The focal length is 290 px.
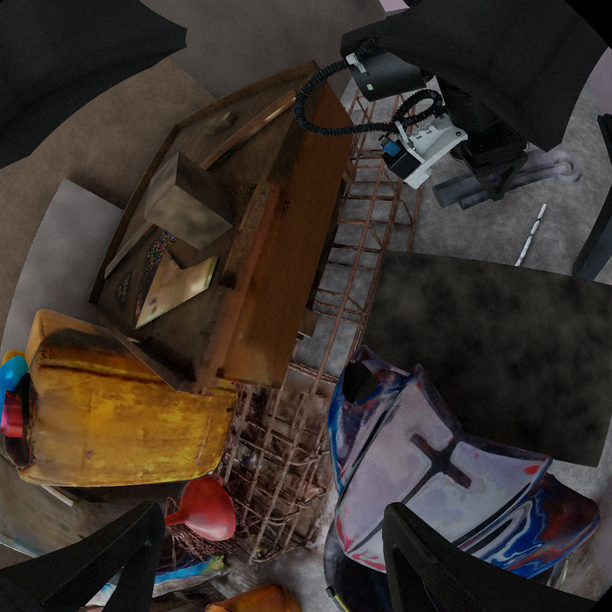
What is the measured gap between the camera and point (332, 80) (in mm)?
972

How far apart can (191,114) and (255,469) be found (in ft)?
2.611

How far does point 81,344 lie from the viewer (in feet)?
0.997

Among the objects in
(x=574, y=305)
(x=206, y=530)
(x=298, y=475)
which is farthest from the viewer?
(x=298, y=475)

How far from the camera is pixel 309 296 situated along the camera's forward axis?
0.484m

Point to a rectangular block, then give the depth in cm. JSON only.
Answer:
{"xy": [192, 199], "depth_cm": 24.9}

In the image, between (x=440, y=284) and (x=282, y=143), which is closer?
(x=282, y=143)

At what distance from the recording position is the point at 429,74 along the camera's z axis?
0.214m

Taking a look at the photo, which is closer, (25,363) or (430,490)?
(430,490)

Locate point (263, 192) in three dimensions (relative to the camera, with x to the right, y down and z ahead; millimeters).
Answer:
(-42, -116, 282)

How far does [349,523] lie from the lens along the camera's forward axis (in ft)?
0.838

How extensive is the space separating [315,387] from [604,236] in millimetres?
552

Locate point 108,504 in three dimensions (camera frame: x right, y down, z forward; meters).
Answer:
(-0.563, 0.576, 0.567)

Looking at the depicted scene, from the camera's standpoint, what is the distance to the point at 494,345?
0.352m

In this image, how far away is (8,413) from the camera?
0.187 metres

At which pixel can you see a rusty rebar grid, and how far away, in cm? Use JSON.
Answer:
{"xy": [367, 226], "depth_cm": 49.9}

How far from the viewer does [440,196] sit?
310 mm

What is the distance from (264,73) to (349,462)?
3.353 feet

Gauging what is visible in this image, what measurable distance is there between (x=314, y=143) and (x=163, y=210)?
225mm
